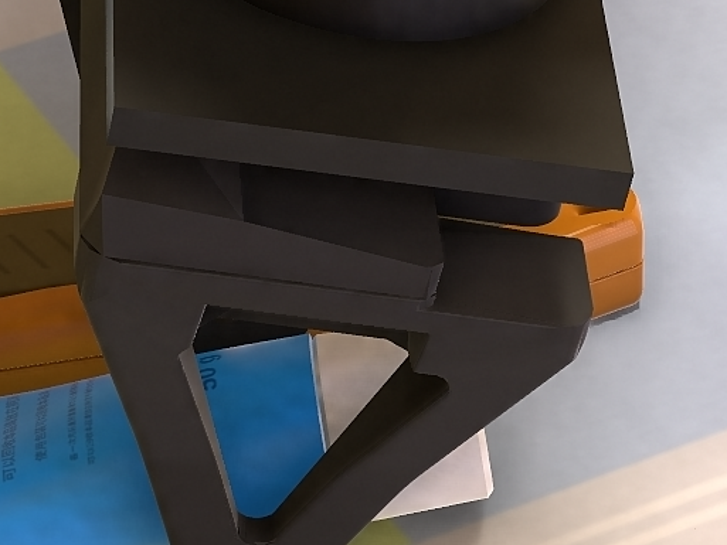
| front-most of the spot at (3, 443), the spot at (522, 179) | spot at (522, 179) |
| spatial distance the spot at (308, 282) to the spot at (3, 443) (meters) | 0.083 |
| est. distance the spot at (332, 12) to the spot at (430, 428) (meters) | 0.063 |
